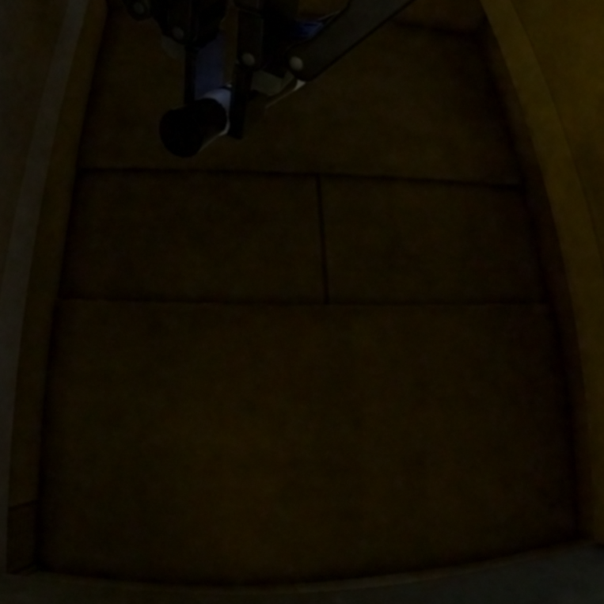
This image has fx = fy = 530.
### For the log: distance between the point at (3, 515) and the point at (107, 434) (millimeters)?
The vector from the point at (3, 515) to the point at (107, 434) has a length of 98 millimetres.

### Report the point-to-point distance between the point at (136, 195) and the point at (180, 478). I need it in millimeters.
A string stretched from the point at (136, 195) to the point at (180, 478) would measure 193 millimetres.

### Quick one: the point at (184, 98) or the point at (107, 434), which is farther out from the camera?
Measured from the camera, the farther of the point at (107, 434) and the point at (184, 98) is the point at (107, 434).

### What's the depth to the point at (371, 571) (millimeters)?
The range from the camera to the point at (371, 571) is 292 millimetres.

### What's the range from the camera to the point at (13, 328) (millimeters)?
Seen from the camera, the point at (13, 328) lies at a depth of 219 millimetres.

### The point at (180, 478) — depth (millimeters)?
The photo places the point at (180, 478) at a depth of 292 millimetres.

